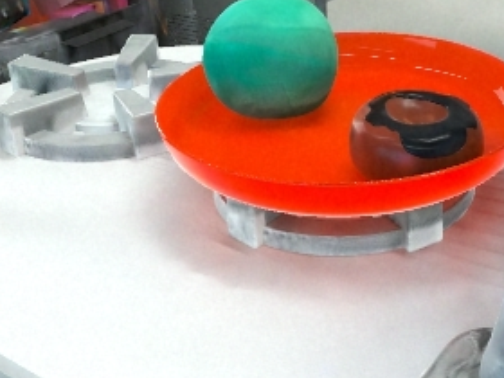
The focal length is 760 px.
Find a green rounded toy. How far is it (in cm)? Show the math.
Location: (292, 65)
Opposite edges: (203, 54), (338, 54)
Size in pixels = 338 - 203 = 135 px
True size ≈ 6.5 cm
Distance from the camera = focal length * true size / size in pixels = 760 * 6.5 / 135 = 36.6 cm
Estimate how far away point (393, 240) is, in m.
0.335
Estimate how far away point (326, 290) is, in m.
0.313
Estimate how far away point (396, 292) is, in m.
0.311
